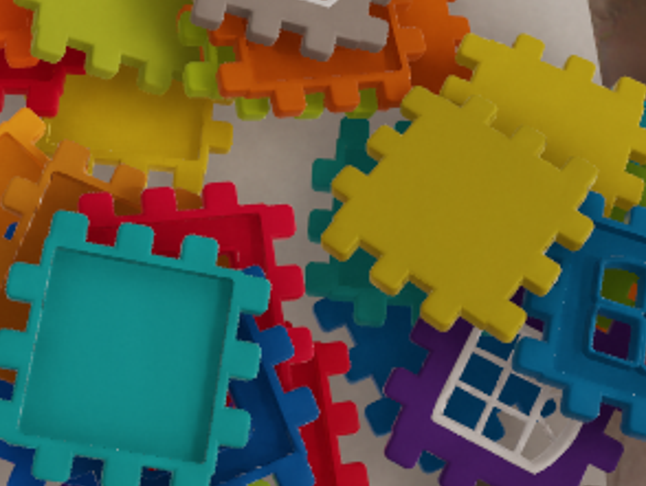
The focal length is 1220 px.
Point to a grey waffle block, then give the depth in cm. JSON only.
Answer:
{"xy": [348, 16], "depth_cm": 30.3}

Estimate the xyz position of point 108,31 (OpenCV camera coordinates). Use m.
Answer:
(-0.054, -0.053, 0.302)

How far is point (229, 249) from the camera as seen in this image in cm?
27.7

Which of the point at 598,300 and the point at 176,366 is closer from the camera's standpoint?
the point at 176,366

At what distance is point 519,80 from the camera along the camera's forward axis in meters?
0.315

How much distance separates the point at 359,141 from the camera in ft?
1.042

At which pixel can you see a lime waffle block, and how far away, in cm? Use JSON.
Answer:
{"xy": [115, 16], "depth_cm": 30.4}

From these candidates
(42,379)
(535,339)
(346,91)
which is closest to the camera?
(42,379)

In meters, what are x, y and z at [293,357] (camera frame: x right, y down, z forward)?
(-0.007, 0.025, 0.275)

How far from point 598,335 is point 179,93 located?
0.403 feet

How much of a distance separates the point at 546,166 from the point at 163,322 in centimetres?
10.0

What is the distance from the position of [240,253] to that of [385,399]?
0.053 metres

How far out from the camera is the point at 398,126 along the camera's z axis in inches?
12.59

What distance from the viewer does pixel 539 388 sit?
0.303m

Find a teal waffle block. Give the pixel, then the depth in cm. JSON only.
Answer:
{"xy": [126, 322], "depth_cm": 26.0}

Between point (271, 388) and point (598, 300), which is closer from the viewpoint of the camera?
point (271, 388)

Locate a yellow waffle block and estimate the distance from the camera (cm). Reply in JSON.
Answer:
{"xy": [429, 205], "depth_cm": 29.0}

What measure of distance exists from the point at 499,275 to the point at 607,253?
32 millimetres

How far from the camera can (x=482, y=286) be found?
0.282 m

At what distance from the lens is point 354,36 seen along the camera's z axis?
30.2cm

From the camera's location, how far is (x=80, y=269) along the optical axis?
0.853 feet
